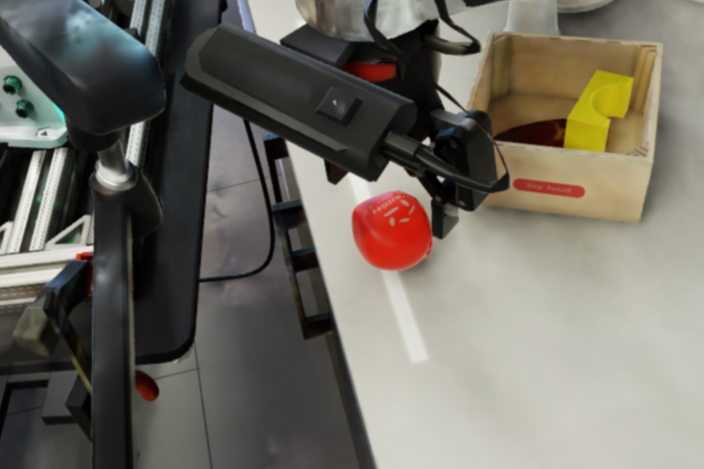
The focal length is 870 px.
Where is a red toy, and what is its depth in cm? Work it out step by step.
Location: (400, 238)
Opposite edges: (379, 194), (404, 268)
Apparent size = sqrt((404 - 379)^2 + (268 - 194)^2) = 78 px
Actual size: about 5.6 cm
Depth = focal length * actual size / apparent size = 870 * 5.6 / 78 = 62.5 cm
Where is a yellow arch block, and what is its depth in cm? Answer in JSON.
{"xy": [587, 124], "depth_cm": 63.5}
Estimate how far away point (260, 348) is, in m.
1.645
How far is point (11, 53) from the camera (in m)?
0.406
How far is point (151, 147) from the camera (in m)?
0.880
